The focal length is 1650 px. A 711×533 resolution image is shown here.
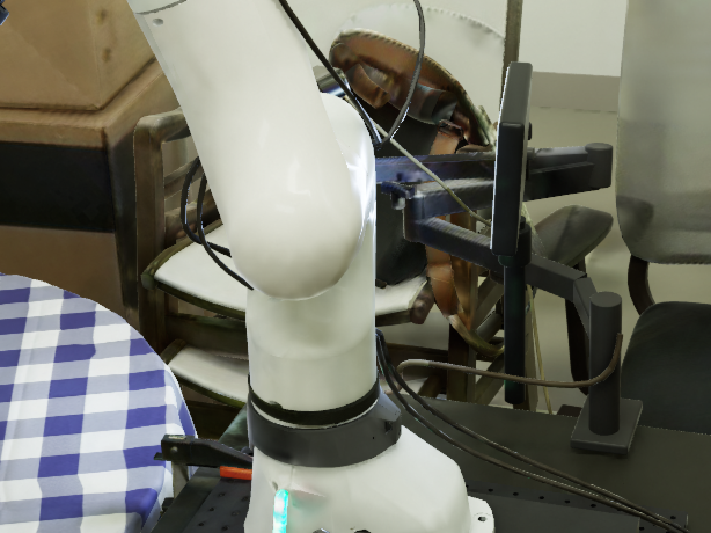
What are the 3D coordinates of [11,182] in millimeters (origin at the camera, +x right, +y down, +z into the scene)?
(-560, -137, 2686)

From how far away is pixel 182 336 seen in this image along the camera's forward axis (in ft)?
8.522

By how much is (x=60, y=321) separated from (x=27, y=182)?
0.670 meters

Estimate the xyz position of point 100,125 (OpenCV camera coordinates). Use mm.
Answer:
(-402, -221, 2602)

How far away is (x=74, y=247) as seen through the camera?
2.705 meters

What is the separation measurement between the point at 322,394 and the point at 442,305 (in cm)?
97.9

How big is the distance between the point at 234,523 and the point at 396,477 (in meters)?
0.243

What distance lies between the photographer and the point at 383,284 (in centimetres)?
239.1

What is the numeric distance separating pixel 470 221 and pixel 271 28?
1108 mm

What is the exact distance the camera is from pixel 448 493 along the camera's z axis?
143.1 cm

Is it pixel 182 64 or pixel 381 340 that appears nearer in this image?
pixel 182 64

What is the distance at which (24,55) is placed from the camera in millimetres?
2640

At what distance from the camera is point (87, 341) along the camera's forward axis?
2.012 meters

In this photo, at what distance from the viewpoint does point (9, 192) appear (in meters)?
2.696

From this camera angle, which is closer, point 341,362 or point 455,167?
point 341,362

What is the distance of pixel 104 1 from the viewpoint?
263.2 centimetres

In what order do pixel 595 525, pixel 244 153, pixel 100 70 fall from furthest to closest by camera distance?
pixel 100 70 > pixel 595 525 > pixel 244 153
